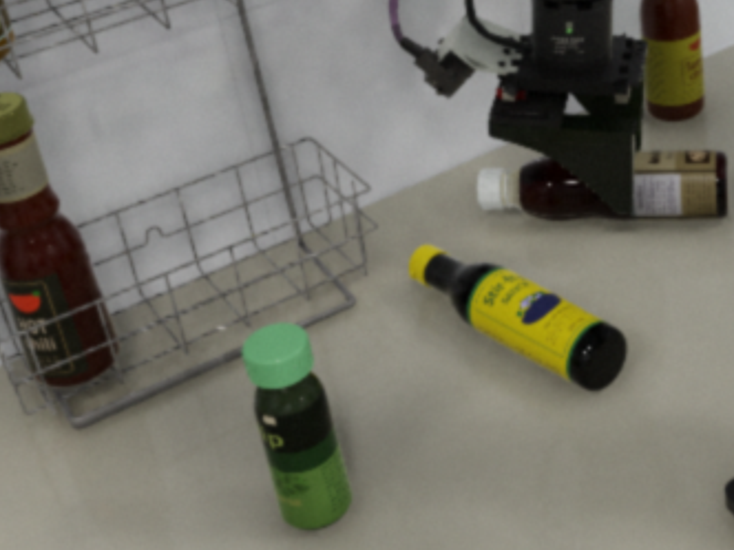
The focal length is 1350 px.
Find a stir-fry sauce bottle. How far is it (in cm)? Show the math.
Position in the image: (591, 356)
Endpoints: (508, 346), (540, 287)
Apparent size = √((540 - 508)² + (346 - 287)²) = 67 px
Physical size ≈ 4.4 cm
Distance from the camera = focal length × physical size / apparent size = 1350 × 4.4 / 67 = 88.7 cm
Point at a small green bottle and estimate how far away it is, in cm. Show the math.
Position in the image: (299, 476)
Endpoints: (267, 463), (340, 444)
Apparent size = √((340 - 267)² + (463 - 444)²) = 75 px
Physical size ≈ 4.1 cm
Distance from the camera = focal length × physical size / apparent size = 1350 × 4.1 / 75 = 73.8 cm
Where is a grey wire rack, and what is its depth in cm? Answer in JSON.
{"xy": [127, 403], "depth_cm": 89.2}
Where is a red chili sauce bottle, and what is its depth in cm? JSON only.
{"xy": [25, 268], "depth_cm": 84.3}
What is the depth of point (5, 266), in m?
0.85
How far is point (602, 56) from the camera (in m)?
0.94
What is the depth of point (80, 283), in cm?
86.7
